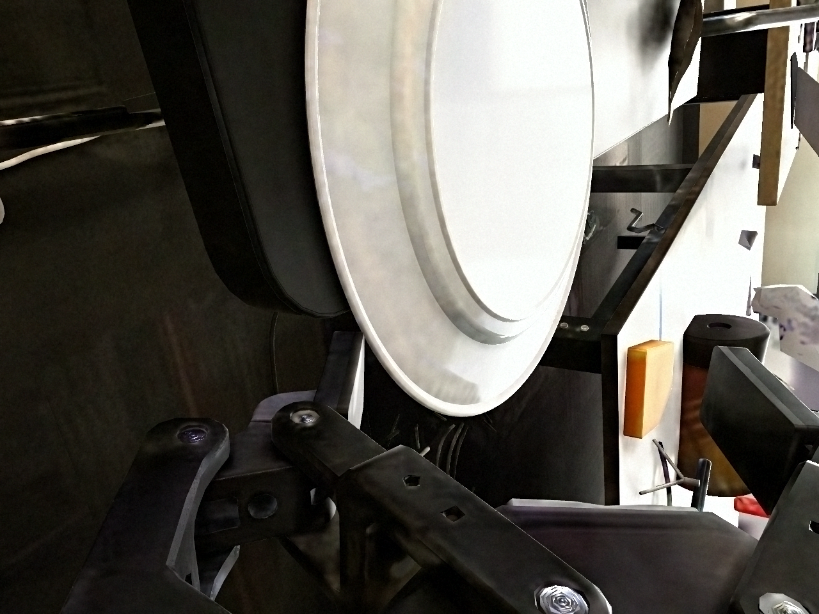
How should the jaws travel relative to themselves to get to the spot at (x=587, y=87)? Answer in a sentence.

The fingertips will meet the spot at (x=587, y=87) after a gripper-frame move of 0.035 m right, 0.058 m up and 0.105 m forward.

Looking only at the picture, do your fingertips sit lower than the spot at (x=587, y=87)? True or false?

True.

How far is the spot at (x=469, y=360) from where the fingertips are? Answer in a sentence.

Distance from the claw tips to the spot at (x=469, y=360) is estimated at 0.028 m.

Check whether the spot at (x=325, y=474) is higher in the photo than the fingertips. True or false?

False.

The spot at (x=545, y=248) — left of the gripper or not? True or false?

false

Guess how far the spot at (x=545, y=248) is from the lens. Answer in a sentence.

From the lens, the spot at (x=545, y=248) is about 0.228 m away.

